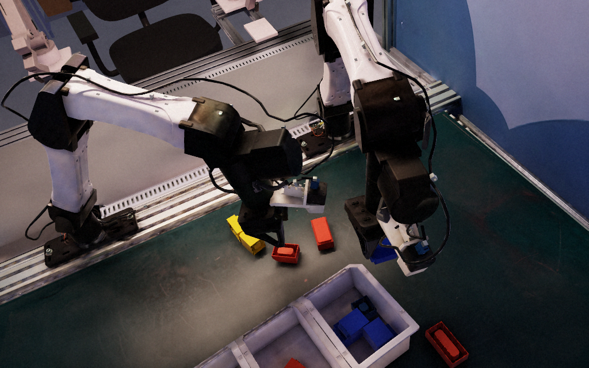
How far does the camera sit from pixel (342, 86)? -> About 90.9 cm
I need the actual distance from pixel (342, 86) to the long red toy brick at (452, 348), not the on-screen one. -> About 50.8 cm
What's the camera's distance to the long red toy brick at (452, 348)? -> About 72.6 cm
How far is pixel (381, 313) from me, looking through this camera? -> About 78.8 cm
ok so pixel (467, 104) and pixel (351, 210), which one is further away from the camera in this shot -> Pixel (467, 104)
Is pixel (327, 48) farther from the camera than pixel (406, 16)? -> No
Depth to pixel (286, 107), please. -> About 123.0 cm
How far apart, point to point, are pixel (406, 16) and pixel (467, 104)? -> About 29.6 cm
